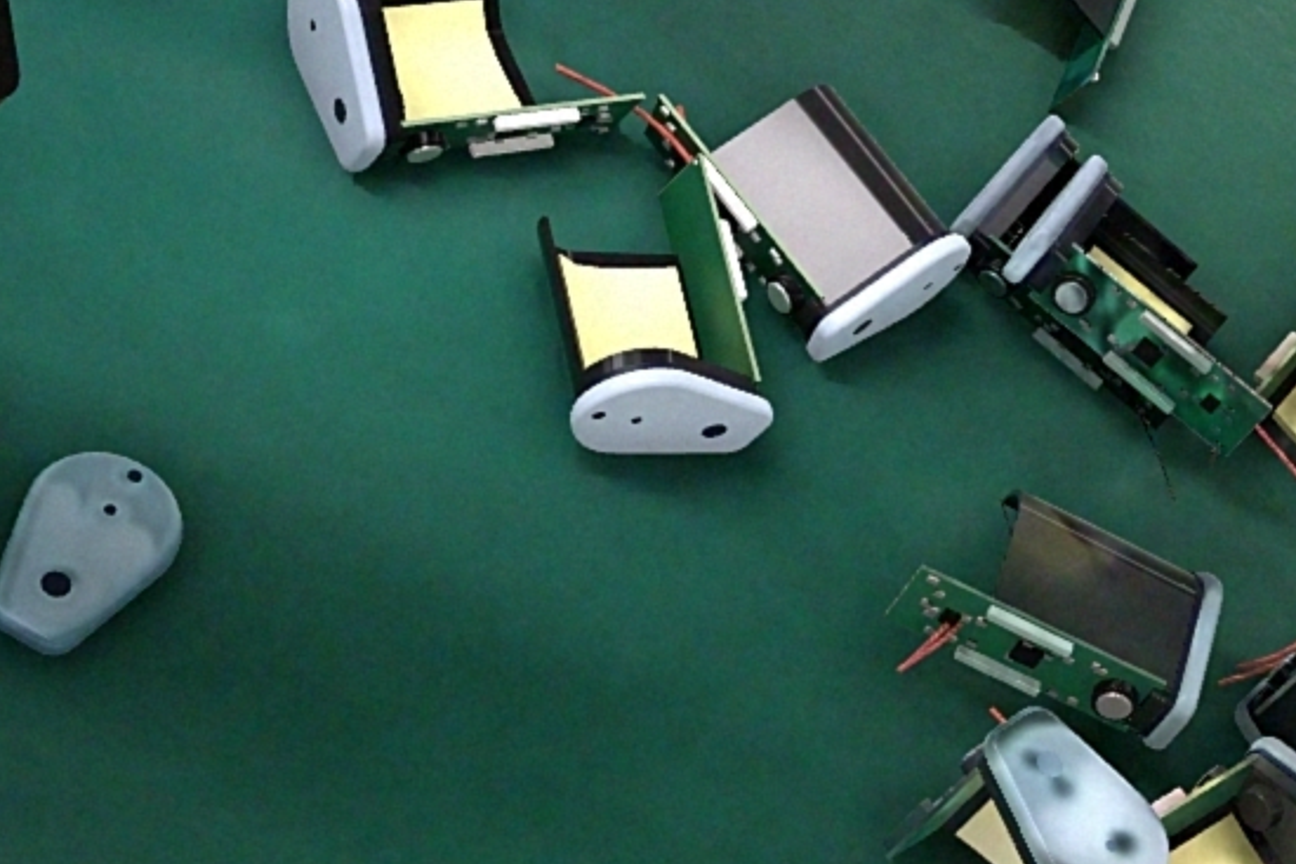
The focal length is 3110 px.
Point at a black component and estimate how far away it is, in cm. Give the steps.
Pixel: (1075, 575)
Edges: (1030, 693), (1082, 520)
Size in pixels = sqrt((1082 - 1030)^2 + (693 - 520)^2) = 181 px
Actual size: about 3.2 cm
Depth = focal length * actual size / size in pixels = 3110 * 3.2 / 181 = 55.0 cm
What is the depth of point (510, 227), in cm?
54.6
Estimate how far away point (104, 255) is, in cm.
50.5
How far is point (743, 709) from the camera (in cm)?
51.8
